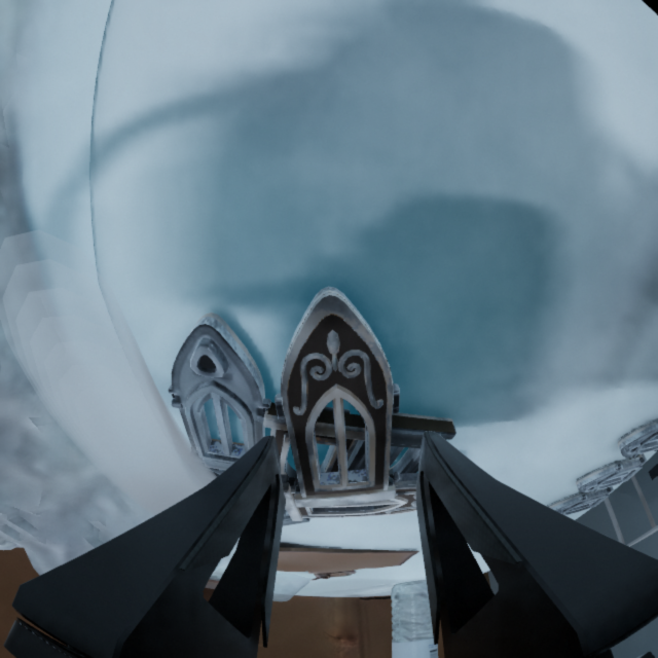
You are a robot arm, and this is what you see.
- nearer of the point at column 66, row 171 and the point at column 304, row 519: point at column 66, row 171
- the point at column 326, row 482 depth from viewpoint (millimetres): 103
- distance the point at column 66, row 171 to the point at column 326, row 482 (millimetres): 126
- distance camera to the point at column 433, row 579 (millimetres): 64
- real distance the point at column 297, row 555 to the point at column 441, row 434 (millimetres): 213
